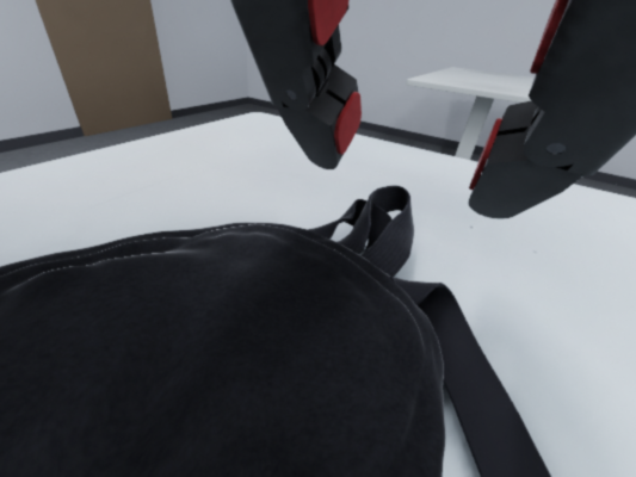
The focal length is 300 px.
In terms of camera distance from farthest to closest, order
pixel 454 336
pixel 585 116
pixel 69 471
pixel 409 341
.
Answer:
pixel 454 336
pixel 409 341
pixel 585 116
pixel 69 471

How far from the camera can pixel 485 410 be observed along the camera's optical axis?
142mm

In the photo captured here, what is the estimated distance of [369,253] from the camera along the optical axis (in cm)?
20.1

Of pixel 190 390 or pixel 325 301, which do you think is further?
pixel 325 301

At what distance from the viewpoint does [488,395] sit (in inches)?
5.78

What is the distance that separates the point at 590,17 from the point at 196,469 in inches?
6.20

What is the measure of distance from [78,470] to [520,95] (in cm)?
168.6

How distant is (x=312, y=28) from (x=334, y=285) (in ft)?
0.385

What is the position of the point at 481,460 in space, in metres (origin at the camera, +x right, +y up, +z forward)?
(0.070, -0.095, 0.128)

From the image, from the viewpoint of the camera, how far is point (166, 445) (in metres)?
0.080

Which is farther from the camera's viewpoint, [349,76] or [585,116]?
[349,76]

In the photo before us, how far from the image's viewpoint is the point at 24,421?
82 mm

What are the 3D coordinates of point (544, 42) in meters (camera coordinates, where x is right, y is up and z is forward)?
(0.069, 0.060, 0.091)

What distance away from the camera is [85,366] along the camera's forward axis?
0.096m

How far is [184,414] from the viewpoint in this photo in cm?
8.8

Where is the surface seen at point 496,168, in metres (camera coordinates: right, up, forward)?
(0.084, 0.033, 0.141)

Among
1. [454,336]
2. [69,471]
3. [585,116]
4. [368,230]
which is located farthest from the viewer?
[368,230]

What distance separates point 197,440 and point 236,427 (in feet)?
0.036

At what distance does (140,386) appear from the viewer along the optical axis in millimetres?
99

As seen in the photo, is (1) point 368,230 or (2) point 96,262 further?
(1) point 368,230

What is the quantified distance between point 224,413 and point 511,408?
13.2cm

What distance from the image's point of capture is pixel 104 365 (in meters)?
0.097

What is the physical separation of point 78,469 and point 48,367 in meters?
0.036
